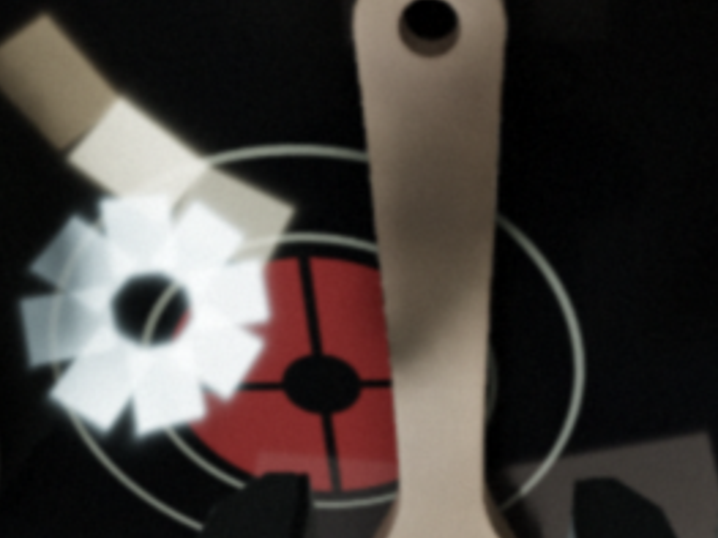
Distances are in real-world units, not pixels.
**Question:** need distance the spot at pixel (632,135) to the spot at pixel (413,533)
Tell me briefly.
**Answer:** I get 3.3 inches.

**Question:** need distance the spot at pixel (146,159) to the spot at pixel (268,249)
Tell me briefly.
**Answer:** I get 0.9 inches.

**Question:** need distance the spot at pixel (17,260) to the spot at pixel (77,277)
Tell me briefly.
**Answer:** I get 0.4 inches.

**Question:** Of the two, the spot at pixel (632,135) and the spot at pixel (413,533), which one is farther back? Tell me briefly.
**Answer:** That's the spot at pixel (413,533).

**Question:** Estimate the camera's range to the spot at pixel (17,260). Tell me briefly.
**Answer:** It's roughly 5.4 inches from the lens.

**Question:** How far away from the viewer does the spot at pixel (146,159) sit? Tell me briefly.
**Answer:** Estimated at 4.9 inches.

